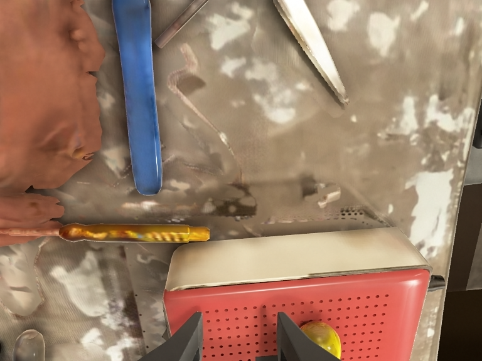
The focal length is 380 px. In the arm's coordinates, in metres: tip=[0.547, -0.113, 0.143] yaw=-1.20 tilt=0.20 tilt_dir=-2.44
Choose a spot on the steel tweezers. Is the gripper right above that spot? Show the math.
Steel tweezers: pixel (317, 48)
Going straight down, the gripper lands at: (231, 213)
Offset right in the image ~ 0.042 m
Offset up in the image ~ 0.097 m
Image right, in the arm's axes = (cos(yaw), sin(yaw)) = (cos(-1.20), sin(-1.20)) = (0.362, -0.932)
Image up, in the arm's axes = (-sin(yaw), cos(yaw)) = (0.932, 0.362)
Move = offset right * image right + offset up * image up = 0.042 * (0.362, -0.932) + 0.097 * (0.932, 0.362) = (0.106, -0.004) m
Goal = tip + move = (0.547, -0.113) + (0.106, -0.004) = (0.653, -0.117) m
Length of the move = sqrt(0.106**2 + (-0.004)**2) = 0.106 m
Lined up (within 0.02 m)? 0.106 >= 0.02, so no
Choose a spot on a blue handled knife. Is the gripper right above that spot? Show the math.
Blue handled knife: pixel (140, 99)
Going straight down, the gripper lands at: (231, 213)
Offset right in the image ~ -0.044 m
Offset up in the image ~ 0.075 m
Image right, in the arm's axes = (cos(yaw), sin(yaw)) = (cos(-1.20), sin(-1.20)) = (0.362, -0.932)
Image up, in the arm's axes = (-sin(yaw), cos(yaw)) = (0.932, 0.362)
Move = offset right * image right + offset up * image up = -0.044 * (0.362, -0.932) + 0.075 * (0.932, 0.362) = (0.054, 0.068) m
Goal = tip + move = (0.547, -0.113) + (0.054, 0.068) = (0.601, -0.045) m
Length of the move = sqrt(0.054**2 + 0.068**2) = 0.087 m
Lined up (within 0.02 m)? 0.087 >= 0.02, so no
